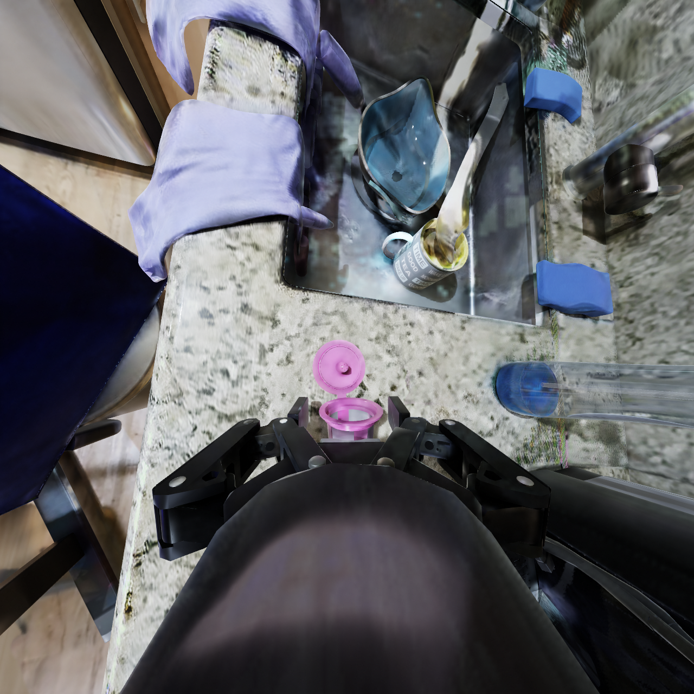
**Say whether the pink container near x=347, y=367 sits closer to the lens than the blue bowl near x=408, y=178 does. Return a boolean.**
True

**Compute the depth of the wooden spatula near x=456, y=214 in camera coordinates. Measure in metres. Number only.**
0.31

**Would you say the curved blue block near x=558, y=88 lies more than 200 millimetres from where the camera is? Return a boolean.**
True

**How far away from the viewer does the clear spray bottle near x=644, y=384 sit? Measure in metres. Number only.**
0.16

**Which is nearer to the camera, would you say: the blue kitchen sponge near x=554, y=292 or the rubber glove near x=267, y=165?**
rubber glove

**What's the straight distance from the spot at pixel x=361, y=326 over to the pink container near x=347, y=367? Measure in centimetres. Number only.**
5

